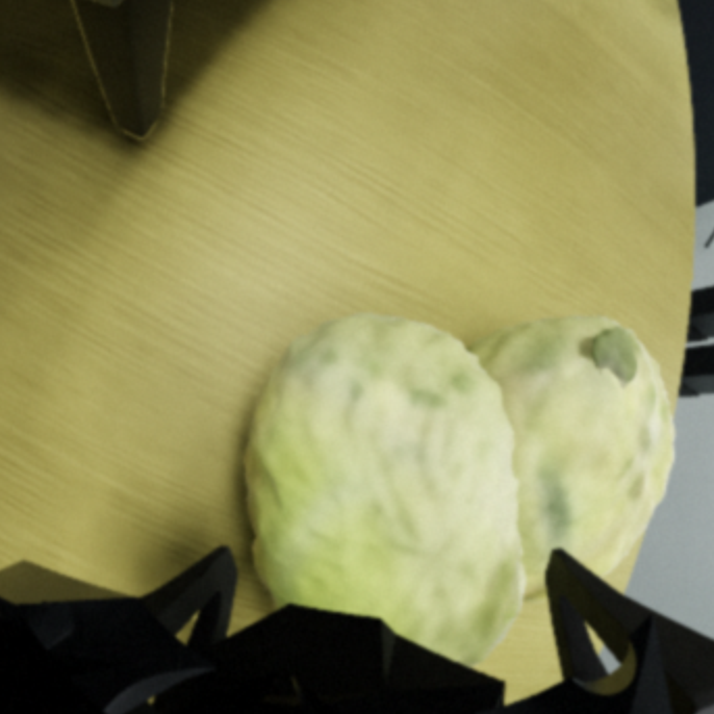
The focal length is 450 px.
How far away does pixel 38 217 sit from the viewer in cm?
17.4

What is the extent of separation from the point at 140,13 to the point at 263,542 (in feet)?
0.64

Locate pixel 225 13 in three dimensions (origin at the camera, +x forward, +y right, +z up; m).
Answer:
(0.205, -0.085, 0.200)

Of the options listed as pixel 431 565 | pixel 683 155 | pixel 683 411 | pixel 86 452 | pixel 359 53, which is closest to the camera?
pixel 431 565

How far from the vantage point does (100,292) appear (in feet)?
0.60

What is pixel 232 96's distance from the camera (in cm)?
20.5

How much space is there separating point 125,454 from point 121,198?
119mm

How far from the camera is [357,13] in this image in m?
0.23

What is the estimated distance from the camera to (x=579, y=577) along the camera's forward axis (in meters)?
0.10

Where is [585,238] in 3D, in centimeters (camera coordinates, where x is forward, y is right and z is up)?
(27.1, 15.6, 7.9)

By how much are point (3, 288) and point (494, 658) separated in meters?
0.34

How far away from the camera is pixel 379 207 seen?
227mm

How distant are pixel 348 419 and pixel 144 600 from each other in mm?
76

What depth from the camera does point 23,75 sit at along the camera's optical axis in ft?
0.55

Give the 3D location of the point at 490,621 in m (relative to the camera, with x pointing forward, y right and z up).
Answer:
(0.121, 0.039, -0.084)

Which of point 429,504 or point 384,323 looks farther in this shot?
point 384,323

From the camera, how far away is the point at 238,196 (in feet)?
0.67

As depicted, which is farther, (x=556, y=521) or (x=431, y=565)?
(x=556, y=521)

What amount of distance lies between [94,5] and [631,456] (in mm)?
272

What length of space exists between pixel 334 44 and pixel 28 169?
188mm

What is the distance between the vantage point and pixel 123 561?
0.18 meters

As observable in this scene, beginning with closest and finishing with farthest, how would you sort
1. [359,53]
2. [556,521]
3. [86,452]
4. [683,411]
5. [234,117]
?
1. [556,521]
2. [86,452]
3. [234,117]
4. [359,53]
5. [683,411]
